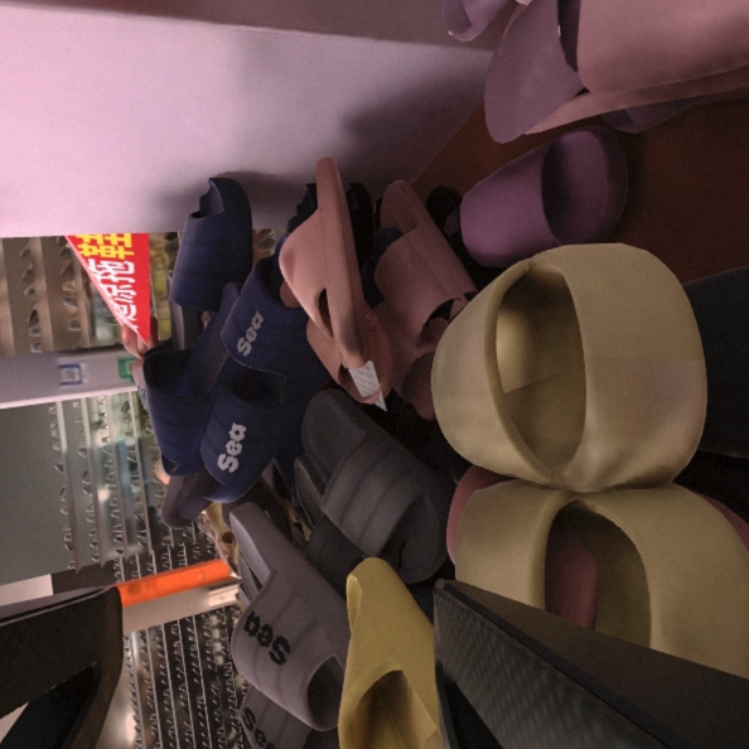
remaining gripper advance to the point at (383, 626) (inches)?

8.4 in ahead.

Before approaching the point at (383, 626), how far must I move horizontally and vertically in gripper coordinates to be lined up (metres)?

You'd move 0.034 m right and 0.135 m down.

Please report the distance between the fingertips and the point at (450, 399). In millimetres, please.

Close to 162 mm.

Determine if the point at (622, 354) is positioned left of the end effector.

No

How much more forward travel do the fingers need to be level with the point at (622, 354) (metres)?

Still 0.077 m.

